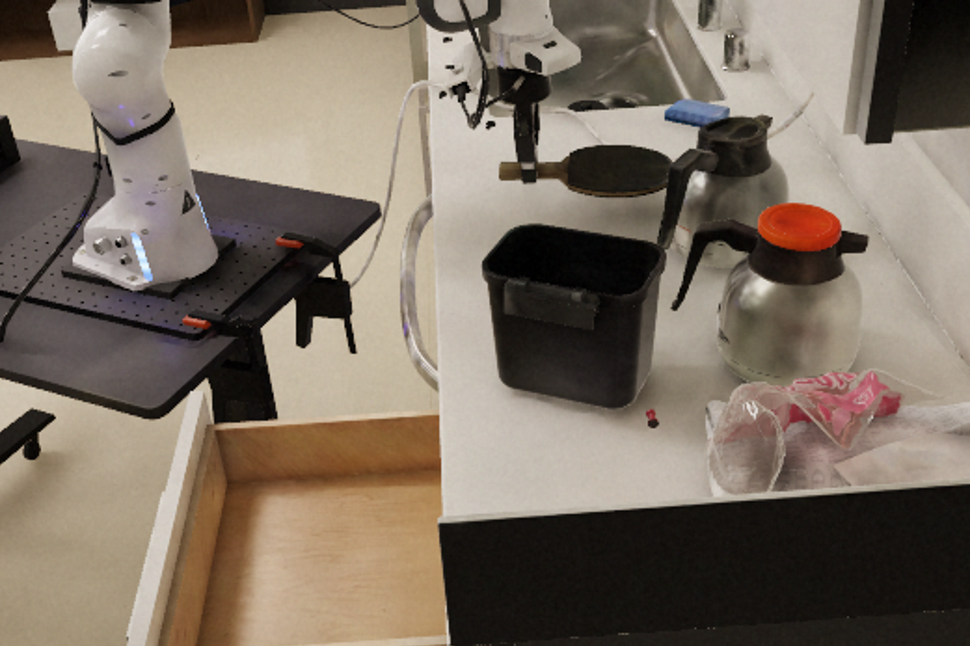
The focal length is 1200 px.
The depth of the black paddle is 1.7 meters.
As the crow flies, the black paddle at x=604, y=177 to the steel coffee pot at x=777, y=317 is 0.5 meters.
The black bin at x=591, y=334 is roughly 0.2 meters across.
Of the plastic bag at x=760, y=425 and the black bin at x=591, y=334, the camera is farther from the black bin.
